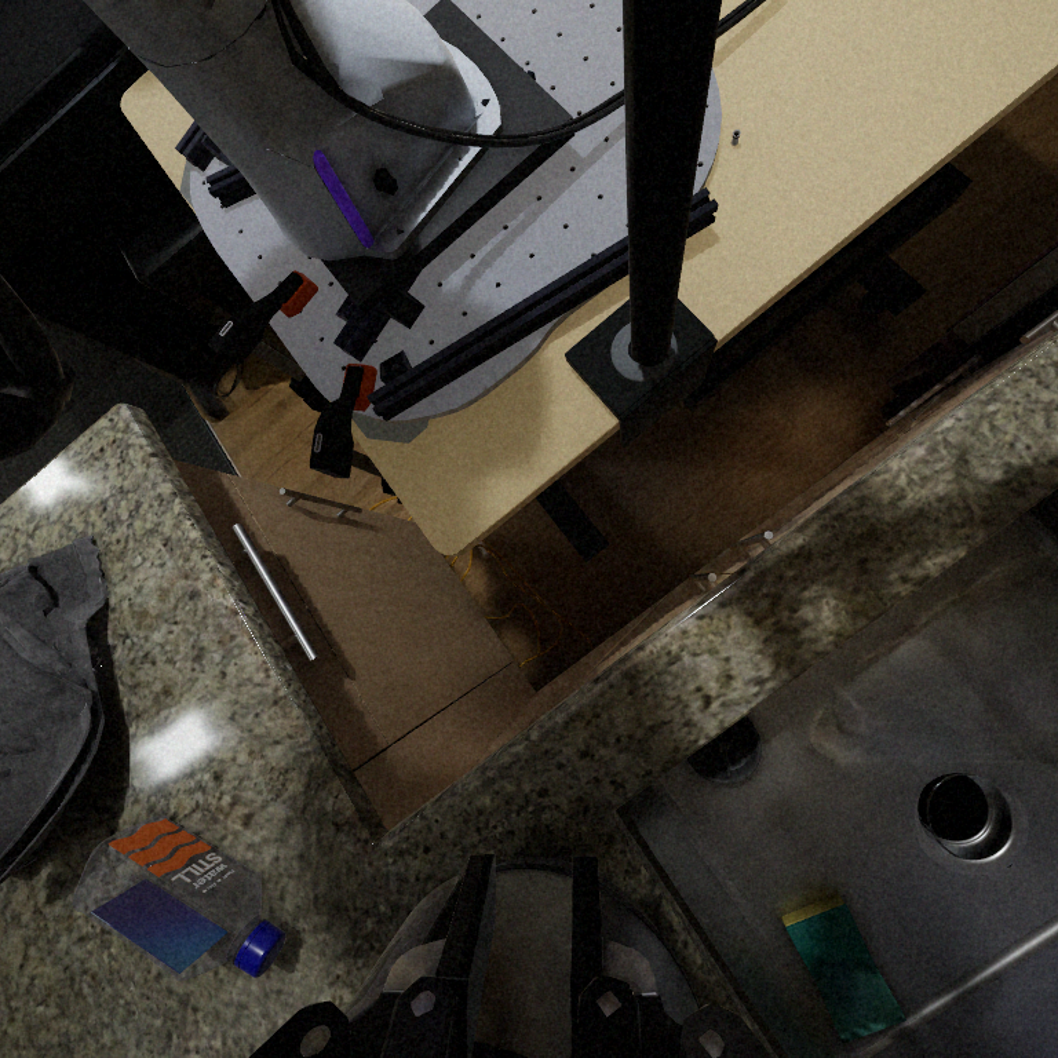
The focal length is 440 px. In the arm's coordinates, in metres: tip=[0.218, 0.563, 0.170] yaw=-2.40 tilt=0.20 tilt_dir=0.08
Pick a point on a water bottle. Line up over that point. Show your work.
Water bottle: at (204, 890)
Spot straight below the gripper: (599, 683)
Error right in the picture ≈ -0.342 m
Error up in the picture ≈ -0.175 m
Picture right, in the arm's axes = (cos(yaw), sin(yaw)) = (cos(-2.40), sin(-2.40)) = (-0.737, -0.675)
Picture up, in the arm's axes = (-sin(yaw), cos(yaw)) = (0.675, -0.737)
Move = error right * picture right + error up * picture up = -0.342 * (-0.737, -0.675) + (-0.175) * (0.675, -0.737) = (0.134, 0.360) m
Goal = tip + move = (0.218, 0.563) + (0.134, 0.360) = (0.352, 0.923) m
Length of the move = sqrt(0.134^2 + 0.360^2) = 0.384 m
Already lined up (within 0.02 m)? 0.384 >= 0.02, so no
